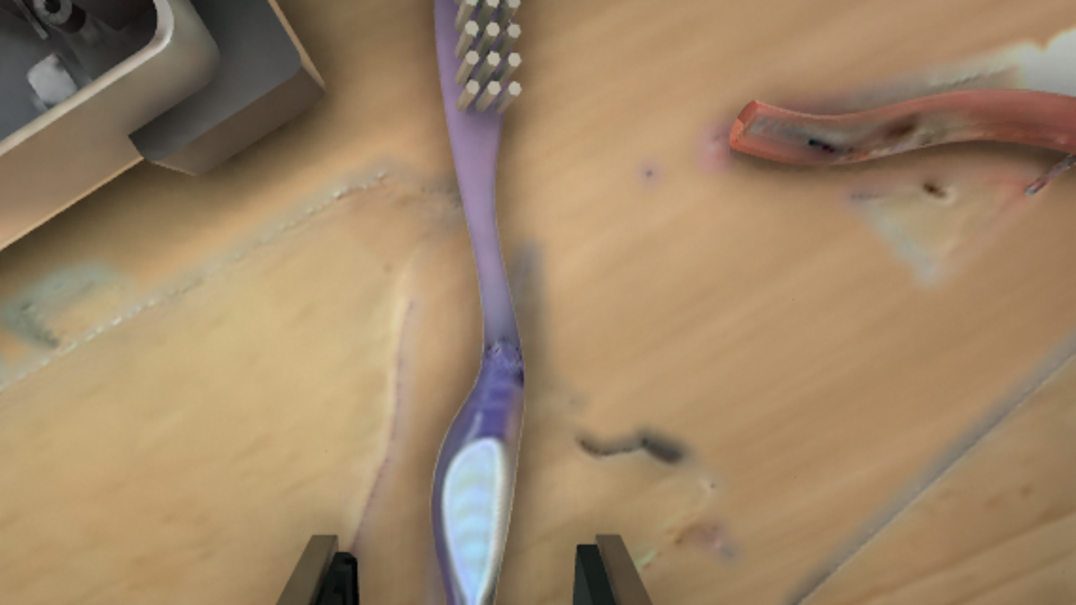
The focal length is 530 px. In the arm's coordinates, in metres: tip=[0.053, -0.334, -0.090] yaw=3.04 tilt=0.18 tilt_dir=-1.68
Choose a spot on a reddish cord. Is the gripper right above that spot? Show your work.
Reddish cord: pixel (978, 112)
Going straight down, the gripper lands at: (466, 575)
Gap right in the picture ≈ 0.077 m
Gap up in the picture ≈ 0.073 m
Picture right, in the arm's axes = (cos(yaw), sin(yaw)) = (cos(3.04), sin(3.04)) = (-0.995, 0.101)
Picture up, in the arm's axes = (-sin(yaw), cos(yaw)) = (-0.101, -0.995)
Move = gap right × picture right + gap up × picture up = 0.077 × (-0.995, 0.101) + 0.073 × (-0.101, -0.995) = (-0.084, -0.065) m
New position = tip + move = (0.053, -0.334) + (-0.084, -0.065) = (-0.031, -0.399) m
Distance to move = √((-0.084)² + (-0.065)²) = 0.106 m
Lined up (within 0.02 m)? 0.106 ≥ 0.02, so no
